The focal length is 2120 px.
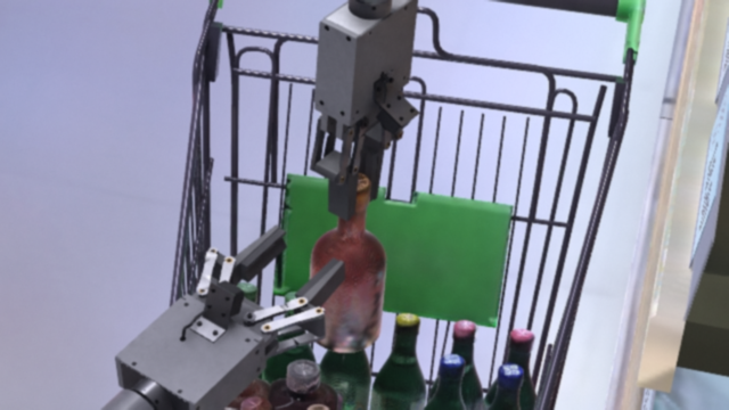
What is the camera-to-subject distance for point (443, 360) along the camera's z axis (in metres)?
2.37

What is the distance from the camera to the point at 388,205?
8.093 ft

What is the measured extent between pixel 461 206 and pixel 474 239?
0.04 meters

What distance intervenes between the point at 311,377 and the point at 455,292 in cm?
20.9

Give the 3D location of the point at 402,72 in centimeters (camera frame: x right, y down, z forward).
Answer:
(3.4, -11.8, 187.7)

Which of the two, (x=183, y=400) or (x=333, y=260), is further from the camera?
(x=333, y=260)

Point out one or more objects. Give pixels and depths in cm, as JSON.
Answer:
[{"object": "grey wire shopping cart", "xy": [428, 270], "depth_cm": 247.9}, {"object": "green bottle", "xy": [395, 382], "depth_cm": 246.0}]

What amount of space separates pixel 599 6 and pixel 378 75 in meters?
0.66

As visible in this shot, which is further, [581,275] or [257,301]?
[257,301]

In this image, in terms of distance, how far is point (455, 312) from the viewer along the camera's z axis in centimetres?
248.8

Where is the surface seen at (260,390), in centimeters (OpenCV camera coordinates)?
(-11.9, 21.2, 242.9)

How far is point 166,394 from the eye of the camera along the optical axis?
1.79 meters

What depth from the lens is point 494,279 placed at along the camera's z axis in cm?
247.4

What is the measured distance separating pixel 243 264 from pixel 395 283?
1.989 feet

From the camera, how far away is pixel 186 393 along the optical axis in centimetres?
178.1

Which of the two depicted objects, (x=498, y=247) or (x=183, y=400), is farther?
(x=498, y=247)

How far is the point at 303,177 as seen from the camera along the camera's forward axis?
2.47 metres

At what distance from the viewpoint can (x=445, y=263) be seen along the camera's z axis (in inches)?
97.45
